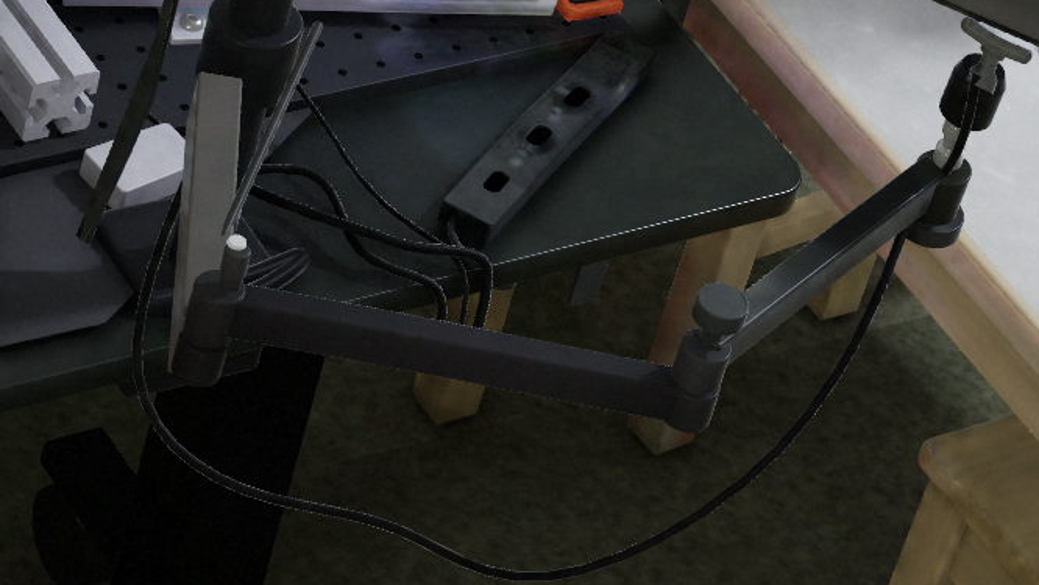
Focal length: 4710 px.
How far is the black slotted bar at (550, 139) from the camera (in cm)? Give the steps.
Physical size ≈ 3.4 cm
Endpoints: (522, 113), (567, 156)
Size in the image = √((567 - 522)² + (156 - 113)²) = 62 px
Distance from the camera = focal length · physical size / size in the image = 4710 · 3.4 / 62 = 258.3 cm
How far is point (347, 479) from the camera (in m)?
3.432
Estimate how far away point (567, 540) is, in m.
3.443
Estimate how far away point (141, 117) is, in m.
2.403
